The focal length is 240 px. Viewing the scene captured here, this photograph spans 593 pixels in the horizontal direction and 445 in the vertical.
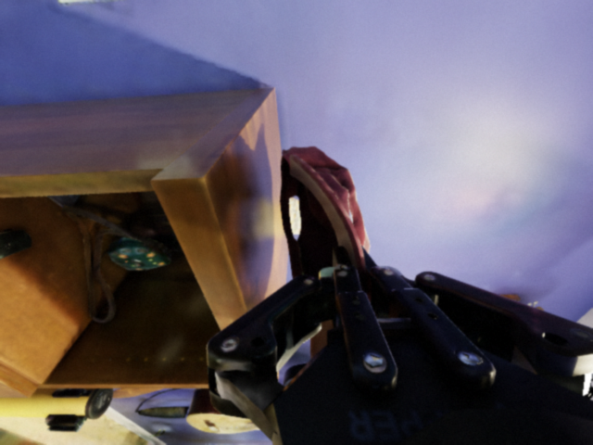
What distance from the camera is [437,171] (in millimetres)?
567

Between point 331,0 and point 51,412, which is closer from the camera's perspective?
point 331,0

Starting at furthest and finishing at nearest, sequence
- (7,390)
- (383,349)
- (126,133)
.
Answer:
(7,390)
(126,133)
(383,349)

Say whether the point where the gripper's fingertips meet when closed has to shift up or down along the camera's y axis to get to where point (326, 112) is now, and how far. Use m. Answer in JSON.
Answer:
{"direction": "up", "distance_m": 0.255}

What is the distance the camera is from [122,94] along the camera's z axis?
48.7 cm

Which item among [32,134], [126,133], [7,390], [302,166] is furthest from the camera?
[7,390]

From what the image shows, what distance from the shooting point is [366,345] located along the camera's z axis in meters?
0.070

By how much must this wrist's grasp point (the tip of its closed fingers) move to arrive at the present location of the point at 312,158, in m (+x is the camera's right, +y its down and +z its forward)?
(-0.016, -0.101, 0.118)

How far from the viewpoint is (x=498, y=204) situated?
2.014 ft

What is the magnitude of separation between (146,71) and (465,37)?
59.3 cm

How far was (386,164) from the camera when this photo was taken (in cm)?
55.9

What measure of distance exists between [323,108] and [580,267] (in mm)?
940

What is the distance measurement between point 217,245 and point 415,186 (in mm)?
561

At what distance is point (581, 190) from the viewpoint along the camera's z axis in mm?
584

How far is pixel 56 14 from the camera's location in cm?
41.6

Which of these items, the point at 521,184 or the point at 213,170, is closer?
the point at 213,170

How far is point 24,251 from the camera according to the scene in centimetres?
36.2

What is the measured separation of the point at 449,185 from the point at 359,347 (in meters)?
0.644

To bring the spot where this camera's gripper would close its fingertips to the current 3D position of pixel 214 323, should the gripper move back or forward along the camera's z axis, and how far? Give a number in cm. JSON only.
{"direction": "forward", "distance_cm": 28.4}

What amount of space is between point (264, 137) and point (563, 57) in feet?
1.862

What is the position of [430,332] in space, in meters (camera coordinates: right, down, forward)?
(0.042, 0.034, 0.074)

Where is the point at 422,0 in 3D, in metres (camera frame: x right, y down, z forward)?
(0.207, -0.366, 0.391)

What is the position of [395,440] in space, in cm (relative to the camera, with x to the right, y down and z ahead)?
(2.1, 4.7, 5.1)

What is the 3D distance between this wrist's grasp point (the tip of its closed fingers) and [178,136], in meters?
0.183

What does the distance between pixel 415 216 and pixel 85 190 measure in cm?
67.0

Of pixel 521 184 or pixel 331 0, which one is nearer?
pixel 331 0

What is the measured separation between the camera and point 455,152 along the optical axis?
0.538 metres
